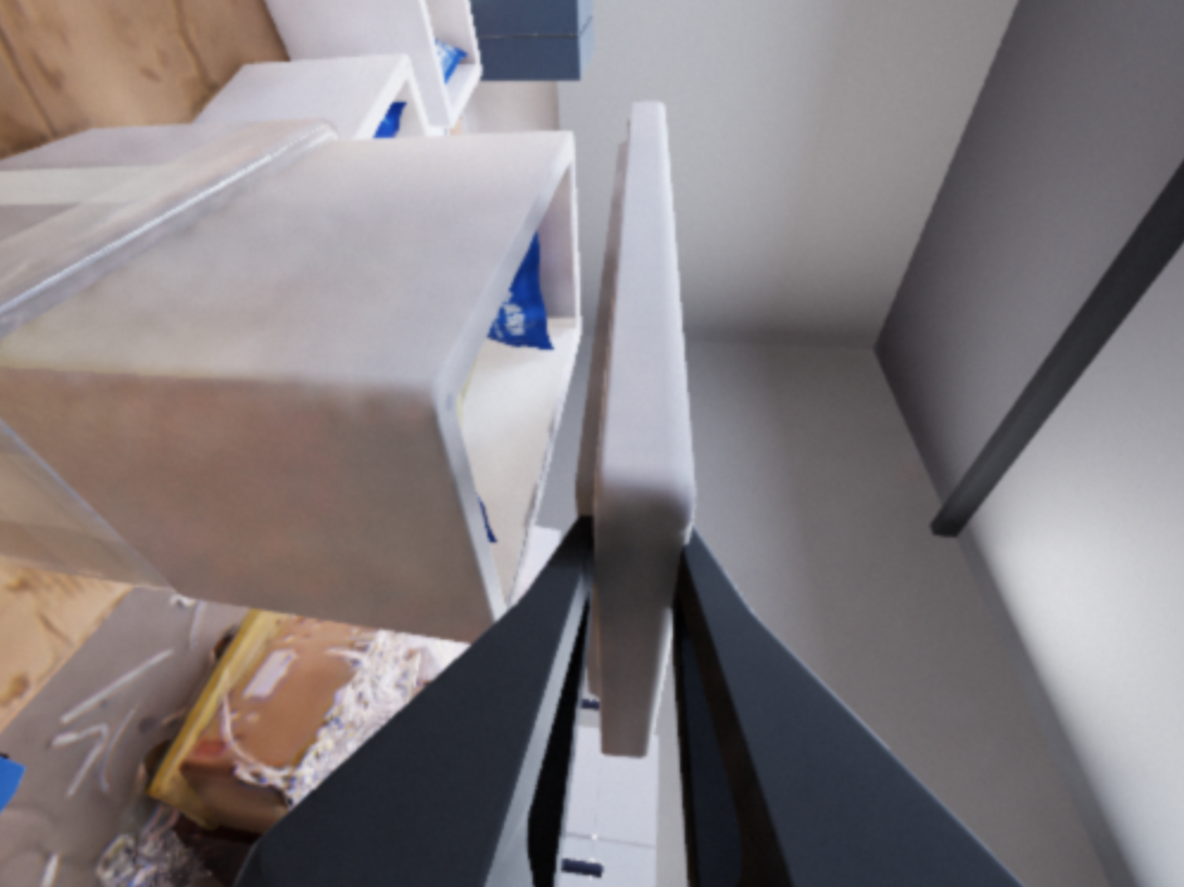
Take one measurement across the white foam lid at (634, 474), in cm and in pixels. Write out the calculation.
True span ≈ 25.9 cm
Edge pixels: (634, 102), (634, 758)
Apparent span = 758 - 102 = 656 px
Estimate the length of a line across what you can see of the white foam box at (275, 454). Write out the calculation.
True span ≈ 20.6 cm
Edge pixels: (265, 181), (281, 613)
Apparent span = sqrt((281 - 265)^2 + (613 - 181)^2) = 432 px
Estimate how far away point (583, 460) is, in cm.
11.4
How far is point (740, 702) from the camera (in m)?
0.058
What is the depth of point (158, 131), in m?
0.338
